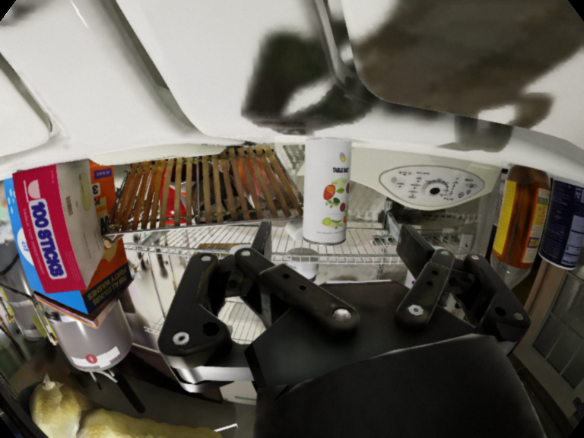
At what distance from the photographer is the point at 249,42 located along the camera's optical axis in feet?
0.229

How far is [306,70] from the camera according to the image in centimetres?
8.3

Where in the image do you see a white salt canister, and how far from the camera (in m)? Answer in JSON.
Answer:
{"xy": [328, 211], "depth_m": 0.202}

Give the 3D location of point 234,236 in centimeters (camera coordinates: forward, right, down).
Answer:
(100.9, -24.3, 7.3)

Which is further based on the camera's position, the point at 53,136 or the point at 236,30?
the point at 53,136

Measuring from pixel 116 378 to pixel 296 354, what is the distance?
1716 mm

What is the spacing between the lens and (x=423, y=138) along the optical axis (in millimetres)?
127

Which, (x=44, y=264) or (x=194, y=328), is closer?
(x=194, y=328)

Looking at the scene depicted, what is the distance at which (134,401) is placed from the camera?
1079 mm

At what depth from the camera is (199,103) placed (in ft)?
0.338

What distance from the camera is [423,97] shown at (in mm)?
96

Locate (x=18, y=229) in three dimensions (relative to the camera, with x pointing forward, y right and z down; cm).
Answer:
(28.5, -59.7, 2.2)

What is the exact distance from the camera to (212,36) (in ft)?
0.214

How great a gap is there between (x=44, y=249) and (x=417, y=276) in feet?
1.152

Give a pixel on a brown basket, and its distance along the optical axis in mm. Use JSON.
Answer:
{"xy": [128, 228], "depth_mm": 442}

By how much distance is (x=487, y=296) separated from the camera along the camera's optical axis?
0.082m

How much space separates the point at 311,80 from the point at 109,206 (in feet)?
1.570

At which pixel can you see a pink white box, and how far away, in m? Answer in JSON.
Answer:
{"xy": [61, 207], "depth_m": 0.172}

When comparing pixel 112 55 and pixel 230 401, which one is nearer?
pixel 112 55

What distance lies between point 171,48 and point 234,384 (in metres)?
1.741
